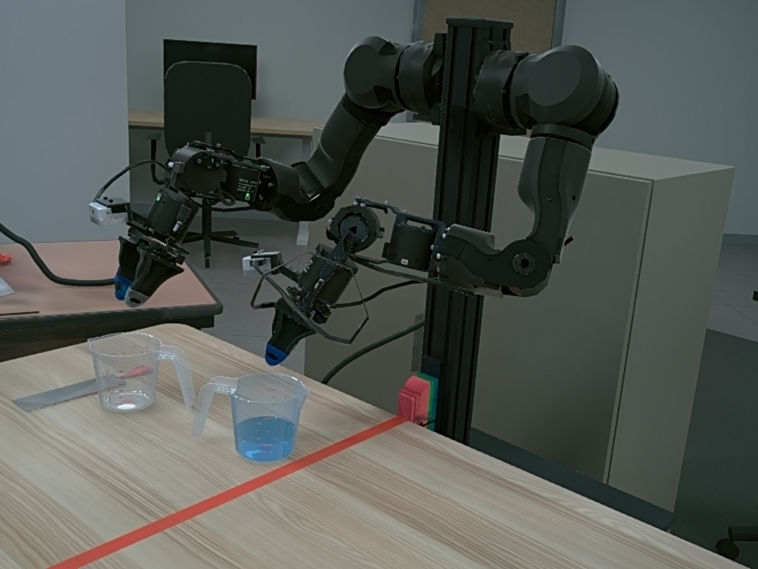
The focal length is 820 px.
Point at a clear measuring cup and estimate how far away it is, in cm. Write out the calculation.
Position in the image: (269, 430)
Edges: (237, 453), (260, 372)
Apparent size = √((260 - 237)² + (453 - 372)²) = 84 px
Real size ≈ 10.5 cm
Distance = focal length · real size / apparent size = 820 · 10.5 / 84 = 102.5 cm
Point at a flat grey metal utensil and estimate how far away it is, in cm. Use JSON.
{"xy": [79, 390], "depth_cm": 117.0}
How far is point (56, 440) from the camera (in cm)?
103.1
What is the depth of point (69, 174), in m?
2.743
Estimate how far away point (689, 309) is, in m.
1.785
